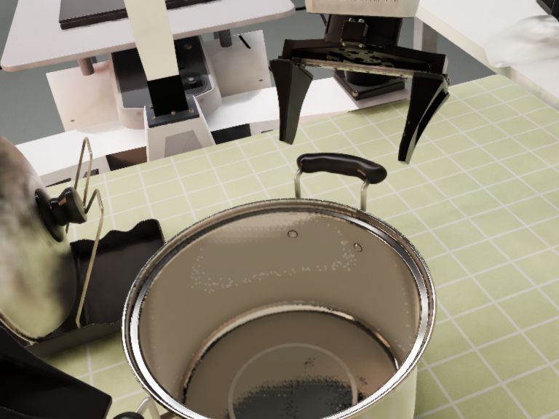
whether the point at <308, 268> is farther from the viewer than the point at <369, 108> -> Nope
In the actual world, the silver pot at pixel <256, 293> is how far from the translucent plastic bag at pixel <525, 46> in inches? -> 27.2
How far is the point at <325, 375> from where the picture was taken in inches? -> 20.4
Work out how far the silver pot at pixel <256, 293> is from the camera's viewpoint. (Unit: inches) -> 22.4
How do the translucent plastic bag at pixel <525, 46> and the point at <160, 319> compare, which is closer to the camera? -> point at <160, 319>
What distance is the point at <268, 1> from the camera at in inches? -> 43.2
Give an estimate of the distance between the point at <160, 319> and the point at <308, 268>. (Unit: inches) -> 5.8
